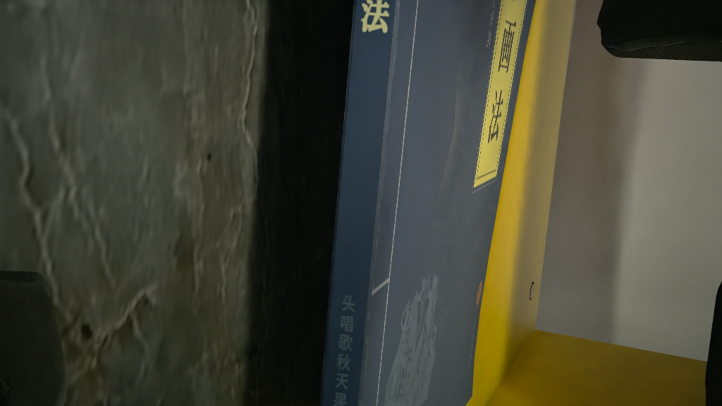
Is pixel (289, 402) sitting left or right of the fingertips? left
After going 3 inches forward, am I still short of pixel (178, 280)? Answer yes or no. No.
Next target pixel (331, 124): what gripper-frame move gets the fingertips there? Answer in inches. Roughly is fine. Use signs: + is right and down and forward. [0, 0, 4]
Check the wrist cam and decide if the hand goes up or down to aim at pixel (289, 402). down
Do you need to move left to be aligned with pixel (178, 280)? Answer yes or no. Yes.
